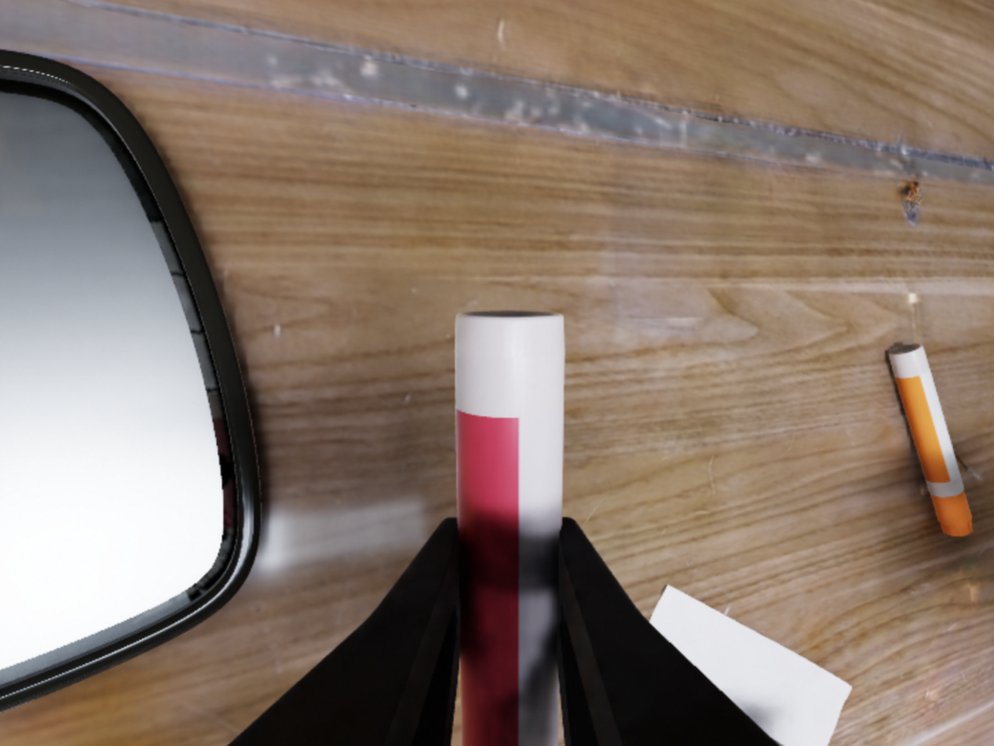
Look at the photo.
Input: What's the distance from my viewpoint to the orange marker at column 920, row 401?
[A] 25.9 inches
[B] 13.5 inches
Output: [B] 13.5 inches
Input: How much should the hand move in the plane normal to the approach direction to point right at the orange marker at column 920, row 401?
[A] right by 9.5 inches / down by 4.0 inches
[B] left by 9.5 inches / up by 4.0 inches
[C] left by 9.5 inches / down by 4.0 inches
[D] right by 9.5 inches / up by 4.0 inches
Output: [A] right by 9.5 inches / down by 4.0 inches
